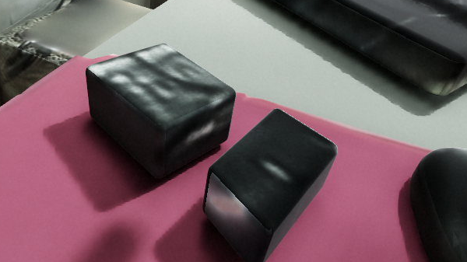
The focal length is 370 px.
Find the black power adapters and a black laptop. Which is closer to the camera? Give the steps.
Black power adapters: pixel (152, 106), depth ≈ 16.3 cm
Black laptop: pixel (451, 1), depth ≈ 35.8 cm
Depths: 16.3 < 35.8
Answer: black power adapters
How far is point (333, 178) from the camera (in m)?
0.194
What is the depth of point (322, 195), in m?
0.183
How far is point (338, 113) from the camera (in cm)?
25.7
